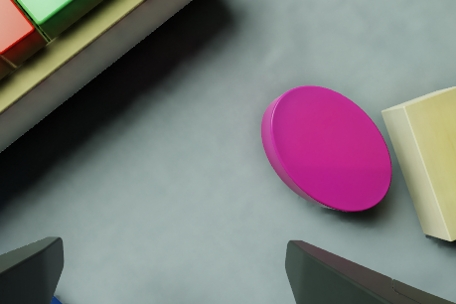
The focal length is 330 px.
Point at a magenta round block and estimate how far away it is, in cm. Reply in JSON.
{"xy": [317, 122], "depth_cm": 13.3}
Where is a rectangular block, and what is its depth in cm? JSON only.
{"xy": [438, 149], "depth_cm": 13.7}
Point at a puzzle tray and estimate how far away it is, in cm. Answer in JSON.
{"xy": [138, 1], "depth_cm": 11.2}
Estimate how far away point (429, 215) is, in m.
0.144
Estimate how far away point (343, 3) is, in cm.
15.0
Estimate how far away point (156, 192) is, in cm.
14.1
